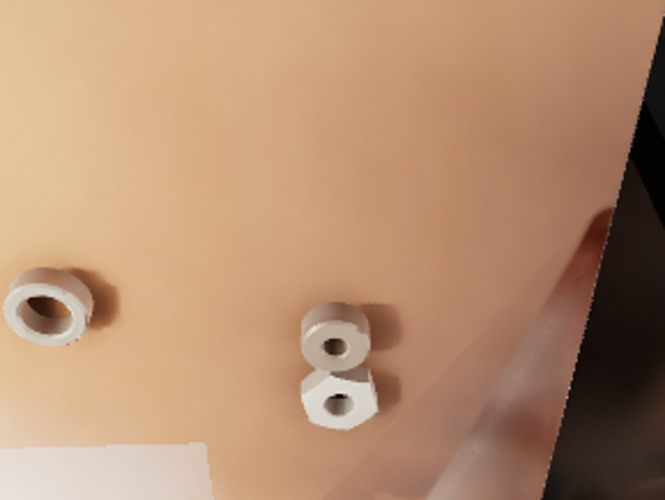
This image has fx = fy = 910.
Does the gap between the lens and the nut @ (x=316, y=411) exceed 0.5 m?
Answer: no
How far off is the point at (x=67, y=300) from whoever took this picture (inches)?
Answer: 8.4 in
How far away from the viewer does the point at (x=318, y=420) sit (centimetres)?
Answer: 24.0 cm
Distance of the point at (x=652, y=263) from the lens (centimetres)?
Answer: 117.6 cm
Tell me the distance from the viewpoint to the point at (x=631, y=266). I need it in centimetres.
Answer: 117.8 cm
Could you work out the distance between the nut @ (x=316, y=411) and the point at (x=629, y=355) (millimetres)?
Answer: 1120 mm
